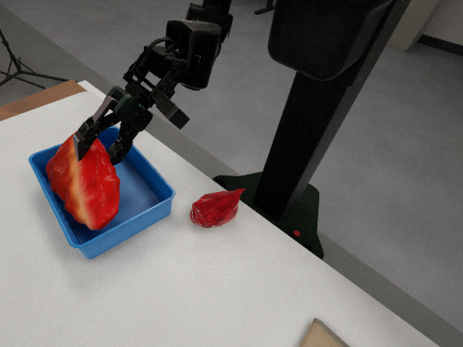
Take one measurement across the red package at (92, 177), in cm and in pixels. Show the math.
Actual span ≈ 12.5 cm
Endpoints: (62, 199), (111, 164)
Span in the image = √((111 - 62)² + (199 - 164)²) = 60 px
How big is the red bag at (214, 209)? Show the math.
Actual span ≈ 10.7 cm
Endpoints: (189, 213), (237, 206)
Span in the image = √((237 - 189)² + (213 - 206)²) = 49 px
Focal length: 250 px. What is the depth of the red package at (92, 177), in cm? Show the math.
Depth = focal length × actual span / span in the image = 250 × 12.5 / 60 = 52.1 cm
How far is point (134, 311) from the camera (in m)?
0.440
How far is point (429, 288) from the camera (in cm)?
129.5
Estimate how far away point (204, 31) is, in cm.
47.7
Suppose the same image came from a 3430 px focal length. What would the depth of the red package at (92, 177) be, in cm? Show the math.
Depth = focal length × actual span / span in the image = 3430 × 12.5 / 60 = 714.6 cm
